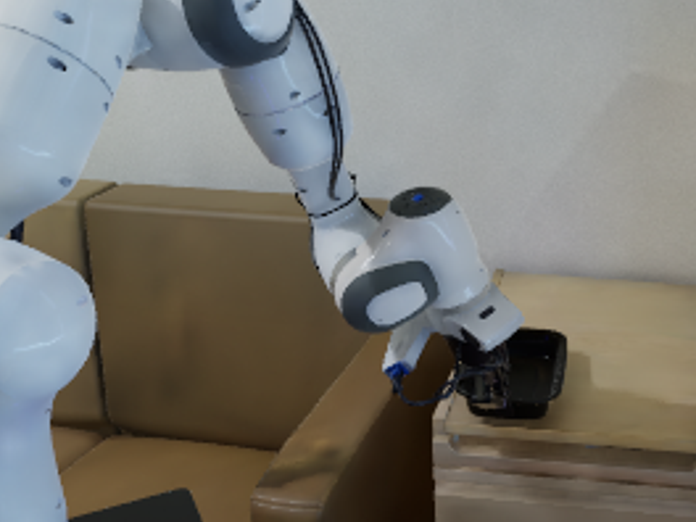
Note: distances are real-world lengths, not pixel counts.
Can you estimate how far point column 175, row 241 is from point column 286, row 241?
0.21 m.
Depth reading at point column 3, row 1?
0.74 m.
In this picture, how far from the camera is point column 286, row 241?
1.76 m.
What's the z-distance of point column 254, row 357 from the camera?
1.82 m.
